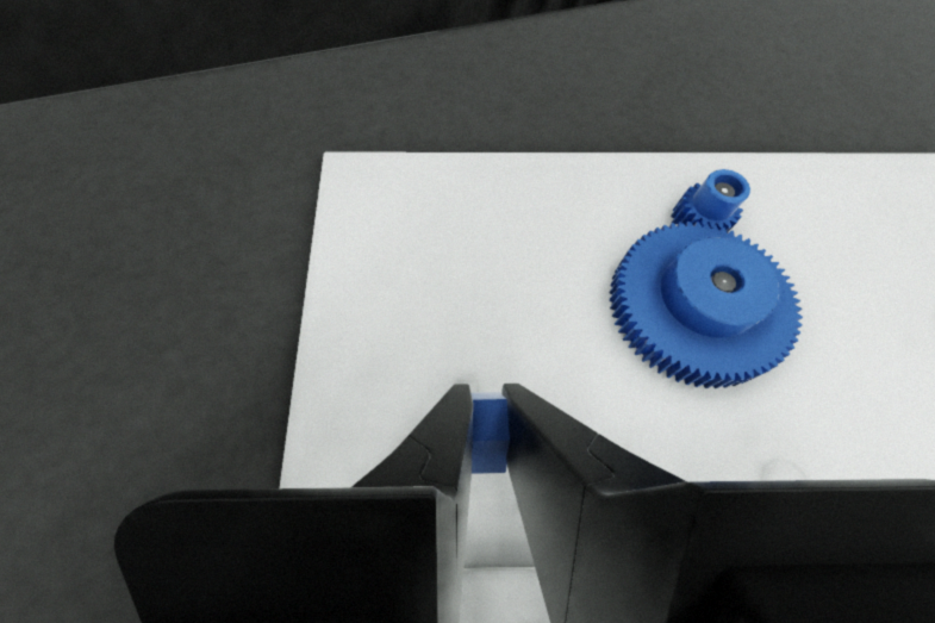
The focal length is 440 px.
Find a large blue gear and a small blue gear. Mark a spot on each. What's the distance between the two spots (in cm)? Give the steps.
Large blue gear: at (762, 332), depth: about 14.7 cm
Small blue gear: at (699, 201), depth: about 16.3 cm
Offset in the image plane: about 5.1 cm
Depth offset = 16.3 - 14.7 = 1.6 cm
Straight-line distance = sqrt(offset in the image plane^2 + depth offset^2) = sqrt(5.1^2 + 1.6^2) = 5.3 cm
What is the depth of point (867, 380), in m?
0.151
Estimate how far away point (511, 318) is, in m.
0.158
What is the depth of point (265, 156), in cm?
19.4
